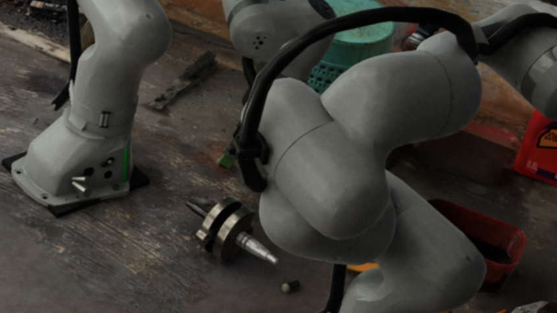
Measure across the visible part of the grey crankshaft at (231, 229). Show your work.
Physical size ≈ 10.3 cm
Endpoints: (228, 197), (234, 255)
Size in the image = √((234 - 228)² + (255 - 197)²) = 58 px
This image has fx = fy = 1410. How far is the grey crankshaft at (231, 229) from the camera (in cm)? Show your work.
Depth = focal length · physical size / size in the image = 1410 · 10.3 / 58 = 250.4 cm
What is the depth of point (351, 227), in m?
1.621
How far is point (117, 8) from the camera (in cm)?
223.0
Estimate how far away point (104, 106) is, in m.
2.378
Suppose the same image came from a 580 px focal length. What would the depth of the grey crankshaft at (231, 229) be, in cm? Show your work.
Depth = focal length · physical size / size in the image = 580 · 10.3 / 58 = 103.0 cm
